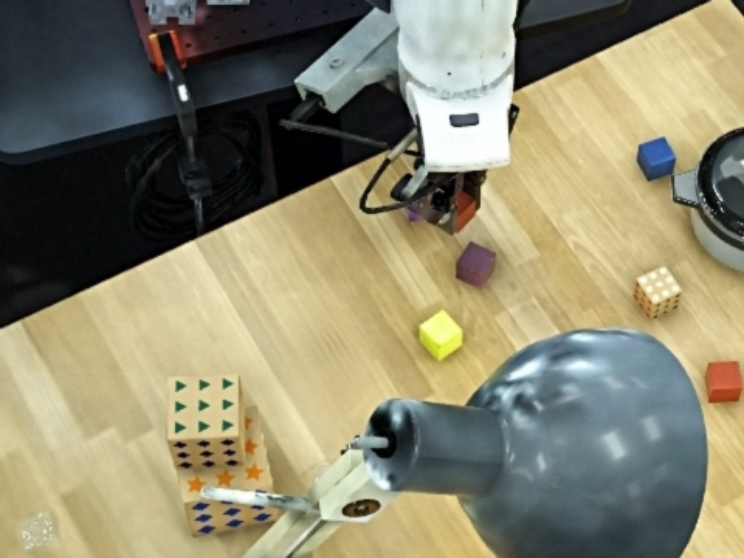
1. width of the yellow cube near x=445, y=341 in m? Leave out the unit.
0.03
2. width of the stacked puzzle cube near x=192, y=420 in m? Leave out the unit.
0.06
